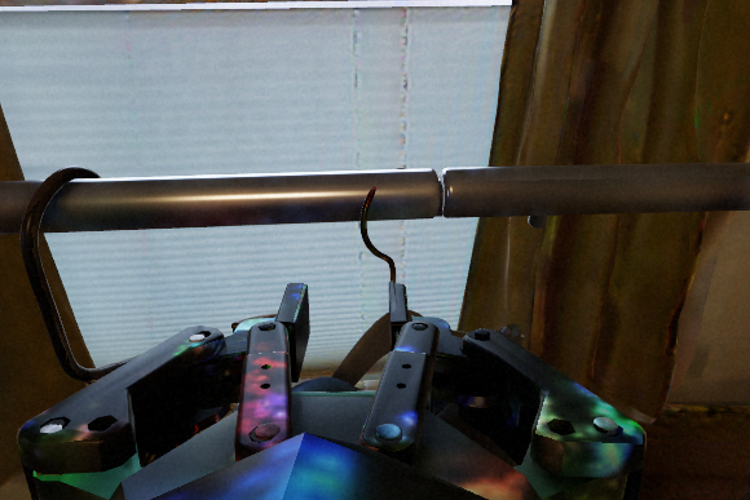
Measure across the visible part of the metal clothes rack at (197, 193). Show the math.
True size: about 2.2 cm
Edges: (411, 168), (412, 219)
Apparent size = sqrt((412 - 411)^2 + (219 - 168)^2) = 51 px
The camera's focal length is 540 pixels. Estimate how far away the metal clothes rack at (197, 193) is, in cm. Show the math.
Distance from the camera = focal length * true size / apparent size = 540 * 2.2 / 51 = 23.3 cm
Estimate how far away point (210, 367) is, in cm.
15.7
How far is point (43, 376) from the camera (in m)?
1.25
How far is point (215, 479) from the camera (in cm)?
7.6
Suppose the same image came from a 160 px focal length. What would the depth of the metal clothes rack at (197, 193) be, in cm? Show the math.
Distance from the camera = focal length * true size / apparent size = 160 * 2.2 / 51 = 6.9 cm
